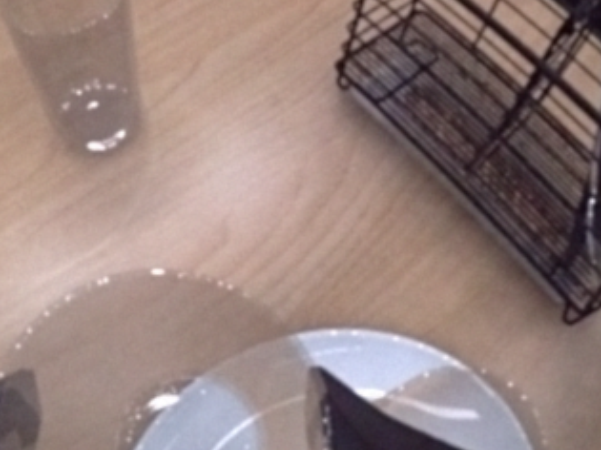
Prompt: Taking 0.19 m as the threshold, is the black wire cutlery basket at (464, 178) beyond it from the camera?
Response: Yes

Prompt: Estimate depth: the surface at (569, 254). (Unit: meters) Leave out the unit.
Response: 0.276

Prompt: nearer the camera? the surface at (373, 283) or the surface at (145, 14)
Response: surface at (373, 283)

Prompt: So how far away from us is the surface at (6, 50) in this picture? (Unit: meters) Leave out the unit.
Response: 0.328

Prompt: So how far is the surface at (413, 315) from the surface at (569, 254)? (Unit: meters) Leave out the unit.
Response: 0.087

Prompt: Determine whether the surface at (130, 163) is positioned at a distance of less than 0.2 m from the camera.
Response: No

